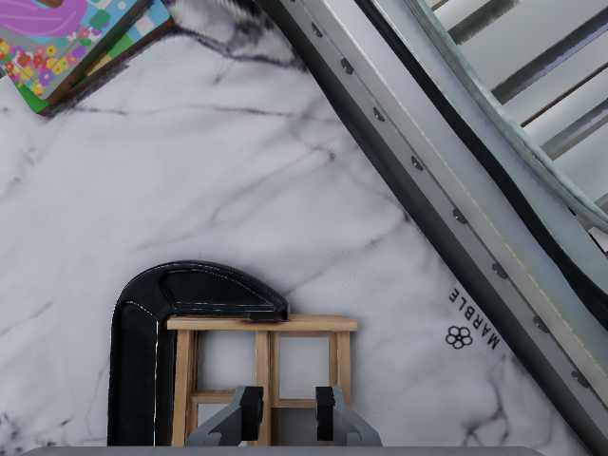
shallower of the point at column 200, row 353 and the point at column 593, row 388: point at column 593, row 388
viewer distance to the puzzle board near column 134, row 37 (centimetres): 19.7
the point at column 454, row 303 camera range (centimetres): 18.7
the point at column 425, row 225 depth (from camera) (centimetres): 19.5
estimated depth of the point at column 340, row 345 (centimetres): 17.8
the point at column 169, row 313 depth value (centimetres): 17.8
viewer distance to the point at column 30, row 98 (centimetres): 19.8
